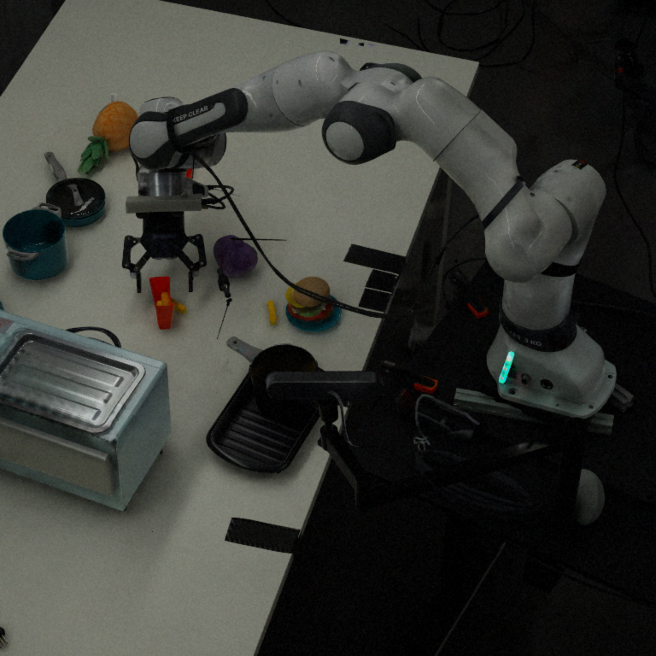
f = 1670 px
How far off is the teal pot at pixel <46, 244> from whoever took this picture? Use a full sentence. In this image, the depth of the teal pot at pixel <46, 244> is roughly 314 centimetres.
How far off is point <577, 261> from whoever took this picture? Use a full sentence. In this image, the depth of point <577, 261> is roughly 268 centimetres.
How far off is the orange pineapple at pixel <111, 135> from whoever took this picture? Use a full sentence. In this image, the depth of the orange pineapple at pixel <111, 135> is roughly 327 centimetres.
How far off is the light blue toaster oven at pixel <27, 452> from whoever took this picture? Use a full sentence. In this image, the depth of the light blue toaster oven at pixel <27, 452> is roughly 265 centimetres.
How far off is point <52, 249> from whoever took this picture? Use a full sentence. In this image, the depth of point <52, 249> is roughly 303 centimetres.
